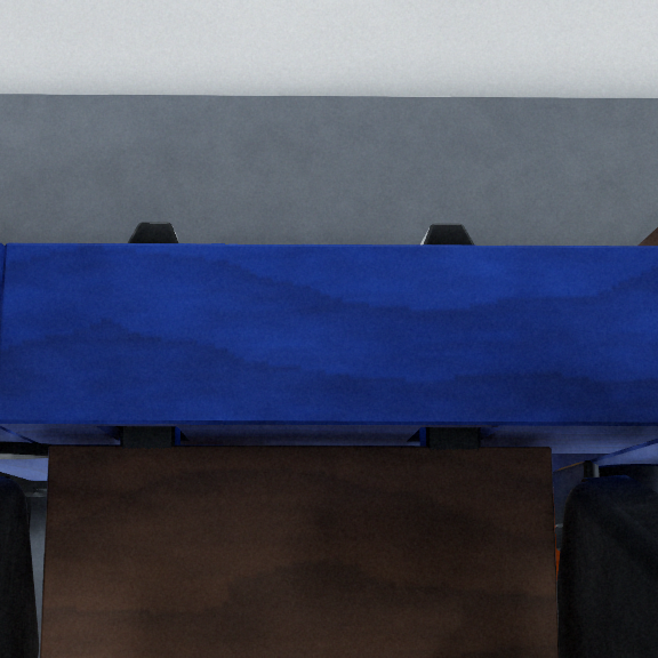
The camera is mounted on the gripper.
Query: How far is the spot at column 31, row 69 in front of your fingers, counting only the direction they point? Report lengths in mm.
Result: Approximately 118 millimetres
Query: I need the distance from the fingertips to the spot at column 142, row 138. Report lengths in mm.
Result: Approximately 106 millimetres
Query: Should the jaws be shifted right to match up with the spot at column 31, row 69? Reply YES or NO.
Result: NO
